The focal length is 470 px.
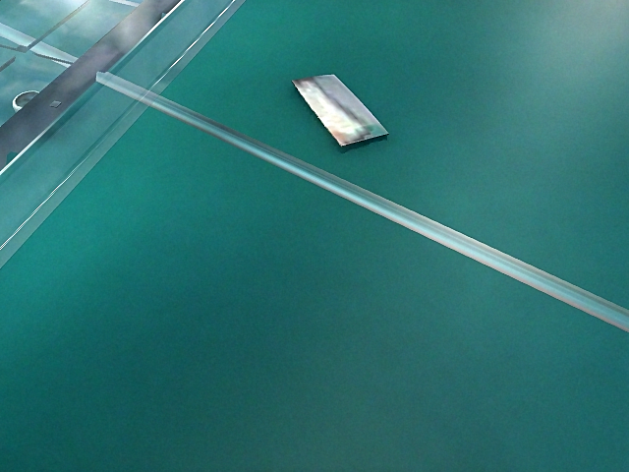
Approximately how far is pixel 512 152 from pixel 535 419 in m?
0.068

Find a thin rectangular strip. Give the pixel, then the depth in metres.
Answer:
[355,128], 0.124 metres

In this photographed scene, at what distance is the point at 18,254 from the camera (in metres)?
0.100

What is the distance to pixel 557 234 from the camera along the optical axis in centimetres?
10.5

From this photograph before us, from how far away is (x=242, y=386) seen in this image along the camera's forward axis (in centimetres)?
8.2

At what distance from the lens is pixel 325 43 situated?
0.504 ft

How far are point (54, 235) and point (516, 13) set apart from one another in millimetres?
164

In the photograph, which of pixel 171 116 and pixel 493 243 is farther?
pixel 171 116

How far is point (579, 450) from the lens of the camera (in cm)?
7.7

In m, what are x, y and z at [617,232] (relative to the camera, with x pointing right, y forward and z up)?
(0.068, 0.106, 0.001)

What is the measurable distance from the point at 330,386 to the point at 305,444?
1.1cm

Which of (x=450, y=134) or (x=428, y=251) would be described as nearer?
(x=428, y=251)

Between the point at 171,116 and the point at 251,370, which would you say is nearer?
the point at 251,370

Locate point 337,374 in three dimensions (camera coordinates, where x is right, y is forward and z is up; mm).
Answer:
(4, 84, -25)

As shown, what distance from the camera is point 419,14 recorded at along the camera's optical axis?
6.57 inches

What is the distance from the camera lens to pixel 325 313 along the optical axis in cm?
9.2

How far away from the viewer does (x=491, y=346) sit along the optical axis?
0.088 metres
